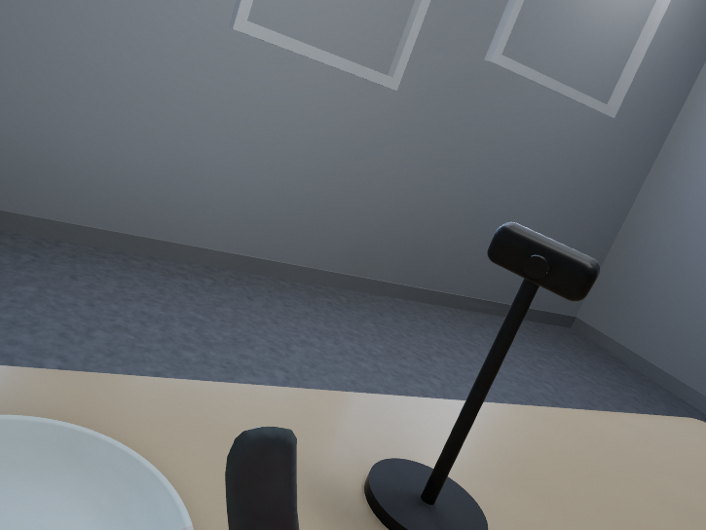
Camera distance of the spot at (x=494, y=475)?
Roughly 0.596 m.
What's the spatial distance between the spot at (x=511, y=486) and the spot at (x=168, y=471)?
Roughly 0.327 m.
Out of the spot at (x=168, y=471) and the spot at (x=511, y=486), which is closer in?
The spot at (x=168, y=471).
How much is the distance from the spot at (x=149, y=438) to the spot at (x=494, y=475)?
Roughly 0.327 m.
